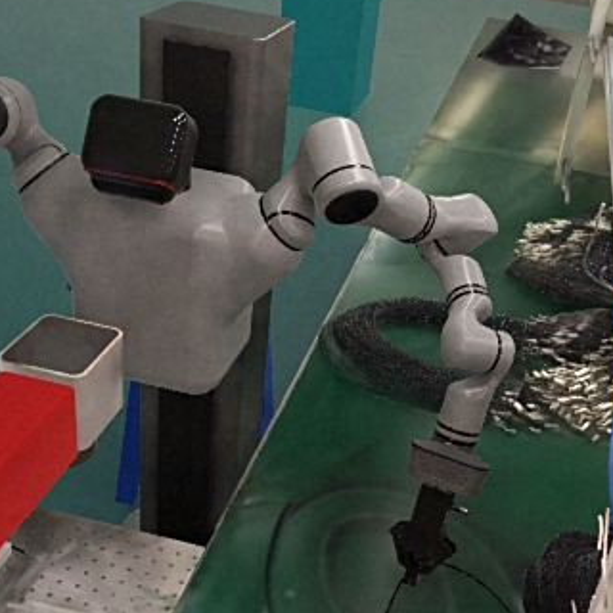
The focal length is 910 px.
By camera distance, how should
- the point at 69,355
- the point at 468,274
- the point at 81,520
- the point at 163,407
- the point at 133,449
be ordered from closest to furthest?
the point at 69,355
the point at 468,274
the point at 81,520
the point at 163,407
the point at 133,449

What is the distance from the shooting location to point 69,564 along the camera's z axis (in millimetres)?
1244

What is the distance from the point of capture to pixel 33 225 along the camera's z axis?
1191mm

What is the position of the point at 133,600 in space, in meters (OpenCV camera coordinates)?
(-0.228, 0.387, 1.195)

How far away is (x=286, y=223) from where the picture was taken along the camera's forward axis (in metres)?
1.111

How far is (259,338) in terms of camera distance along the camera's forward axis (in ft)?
4.829

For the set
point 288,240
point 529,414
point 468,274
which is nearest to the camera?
point 288,240

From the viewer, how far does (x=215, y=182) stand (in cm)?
119.9

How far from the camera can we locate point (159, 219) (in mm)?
1119

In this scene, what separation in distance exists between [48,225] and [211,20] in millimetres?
345

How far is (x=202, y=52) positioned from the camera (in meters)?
1.195

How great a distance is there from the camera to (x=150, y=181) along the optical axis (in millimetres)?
1035

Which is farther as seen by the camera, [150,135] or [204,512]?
[204,512]

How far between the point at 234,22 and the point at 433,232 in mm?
384

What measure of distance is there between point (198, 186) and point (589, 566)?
0.680 meters

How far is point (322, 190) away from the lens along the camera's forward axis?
1.069m

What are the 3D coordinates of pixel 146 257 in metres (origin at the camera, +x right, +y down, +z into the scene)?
(-0.195, -0.059, 1.138)

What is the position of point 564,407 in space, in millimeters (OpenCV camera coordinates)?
(463, 180, 1614)

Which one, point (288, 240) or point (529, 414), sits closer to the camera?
point (288, 240)

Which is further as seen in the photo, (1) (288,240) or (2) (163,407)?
(2) (163,407)

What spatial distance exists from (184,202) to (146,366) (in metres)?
0.229

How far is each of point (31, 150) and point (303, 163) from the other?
35.8cm

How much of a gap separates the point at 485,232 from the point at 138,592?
0.674m
